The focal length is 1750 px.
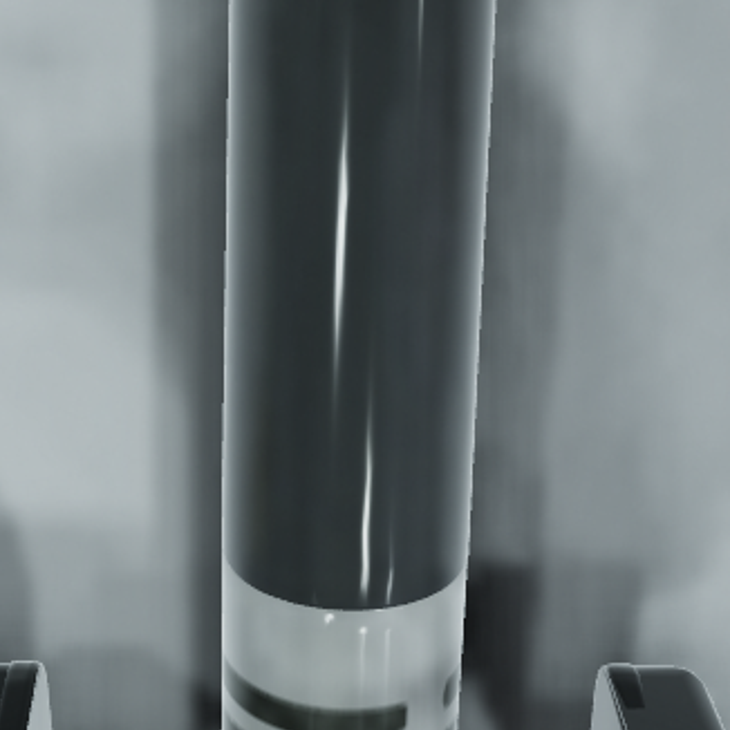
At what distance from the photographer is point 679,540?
0.12 m

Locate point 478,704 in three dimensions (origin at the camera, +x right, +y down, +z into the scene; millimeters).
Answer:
(8, 23, 123)

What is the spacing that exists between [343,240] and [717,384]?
3.3 centimetres

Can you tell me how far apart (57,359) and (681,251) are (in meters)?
0.04

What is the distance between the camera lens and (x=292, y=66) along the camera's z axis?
3.56 inches

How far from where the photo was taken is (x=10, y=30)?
103 mm

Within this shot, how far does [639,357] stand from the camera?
11.4 centimetres

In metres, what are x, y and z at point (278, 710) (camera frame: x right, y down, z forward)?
(-0.005, 0.021, 0.106)

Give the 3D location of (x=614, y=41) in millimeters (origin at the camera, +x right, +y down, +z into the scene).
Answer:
(15, -20, 105)

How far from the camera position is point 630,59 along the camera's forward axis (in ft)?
0.35

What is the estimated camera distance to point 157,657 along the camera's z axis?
120 millimetres

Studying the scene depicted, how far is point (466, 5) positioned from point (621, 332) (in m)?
0.03

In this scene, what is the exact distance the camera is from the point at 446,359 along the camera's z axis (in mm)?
98

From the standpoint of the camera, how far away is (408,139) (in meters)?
0.09

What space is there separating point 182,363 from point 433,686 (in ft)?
0.08

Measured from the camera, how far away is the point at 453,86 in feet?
0.30
